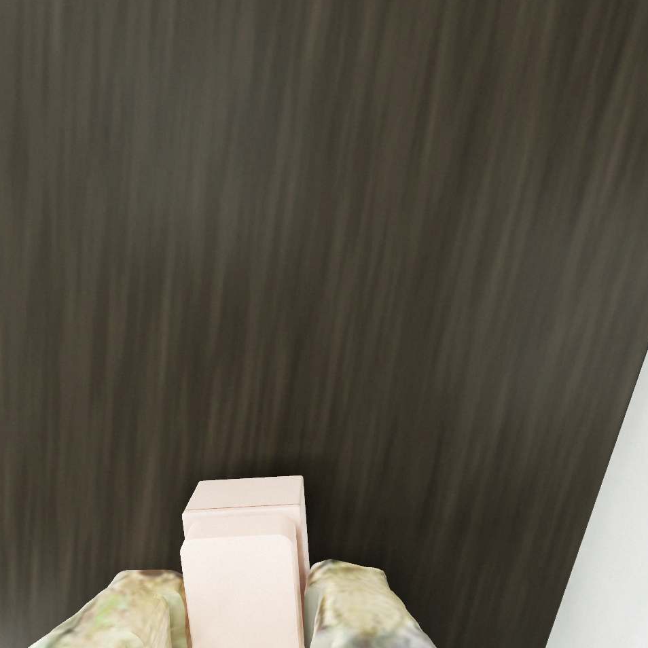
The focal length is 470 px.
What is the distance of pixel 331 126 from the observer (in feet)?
0.284

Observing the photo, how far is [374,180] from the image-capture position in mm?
88

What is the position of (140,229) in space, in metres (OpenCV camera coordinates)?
(-0.035, -0.018, 0.090)

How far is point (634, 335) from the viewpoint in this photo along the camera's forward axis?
0.094 m

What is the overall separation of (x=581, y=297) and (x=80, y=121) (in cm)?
10.0

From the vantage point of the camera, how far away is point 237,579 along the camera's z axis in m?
0.069

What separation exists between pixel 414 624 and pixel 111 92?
0.099 metres

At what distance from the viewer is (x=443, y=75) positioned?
8.5 cm

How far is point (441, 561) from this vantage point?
4.06 inches

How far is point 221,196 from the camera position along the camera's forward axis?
0.291 feet

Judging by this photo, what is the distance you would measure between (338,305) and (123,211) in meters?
0.045

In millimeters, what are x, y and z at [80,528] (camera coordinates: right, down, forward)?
(-53, 45, 102)

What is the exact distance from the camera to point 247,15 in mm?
83

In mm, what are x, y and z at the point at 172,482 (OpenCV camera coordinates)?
(-32, 34, 100)

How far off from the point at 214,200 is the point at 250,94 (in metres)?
0.020

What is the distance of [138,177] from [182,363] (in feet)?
0.119

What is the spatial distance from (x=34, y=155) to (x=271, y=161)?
0.144ft

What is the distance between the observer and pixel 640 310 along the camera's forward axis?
9.3cm
